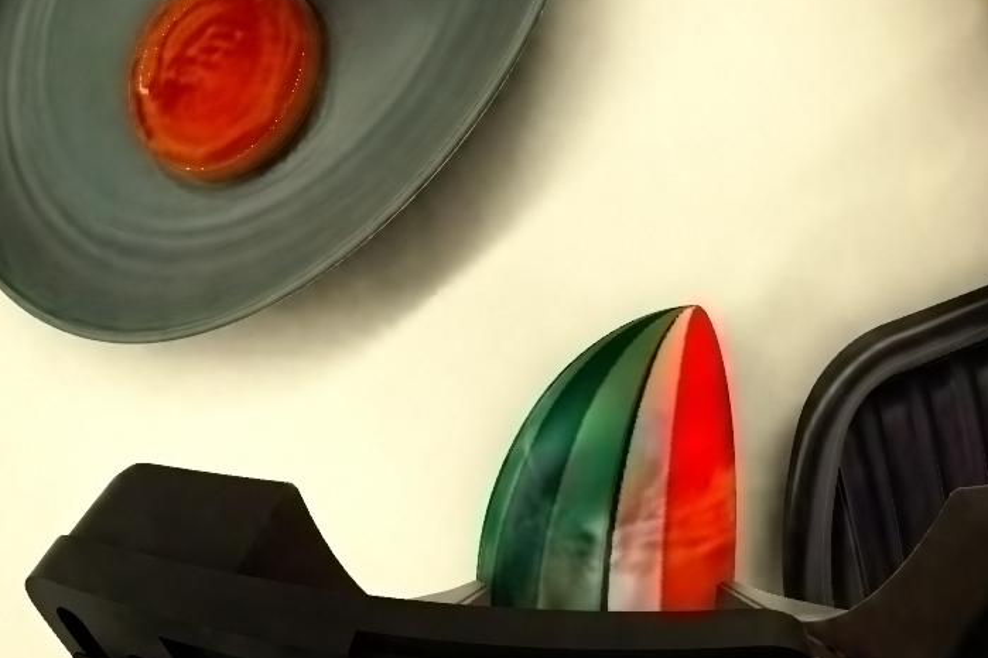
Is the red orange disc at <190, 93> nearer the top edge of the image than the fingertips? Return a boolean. True
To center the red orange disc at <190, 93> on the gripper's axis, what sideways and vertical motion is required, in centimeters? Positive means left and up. (12.9, 11.3)
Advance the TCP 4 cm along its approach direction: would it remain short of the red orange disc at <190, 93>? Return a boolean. True
